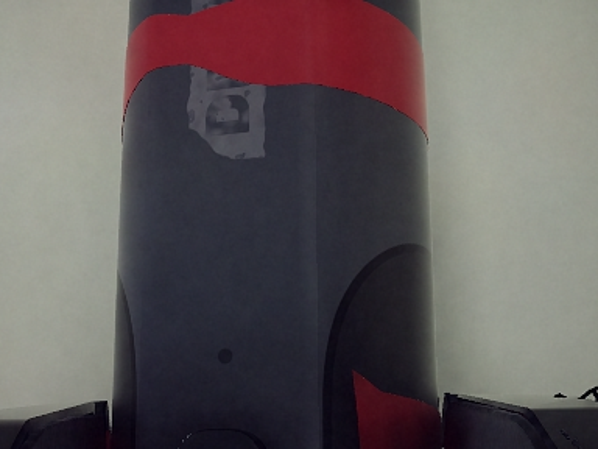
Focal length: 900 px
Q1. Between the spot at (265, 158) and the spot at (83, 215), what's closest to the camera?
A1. The spot at (265, 158).

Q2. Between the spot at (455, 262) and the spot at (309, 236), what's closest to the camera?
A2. The spot at (309, 236).

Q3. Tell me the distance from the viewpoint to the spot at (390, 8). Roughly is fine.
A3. 4 inches.

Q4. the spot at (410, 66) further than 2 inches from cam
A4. Yes.

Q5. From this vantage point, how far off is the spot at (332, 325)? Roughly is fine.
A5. 3 inches.

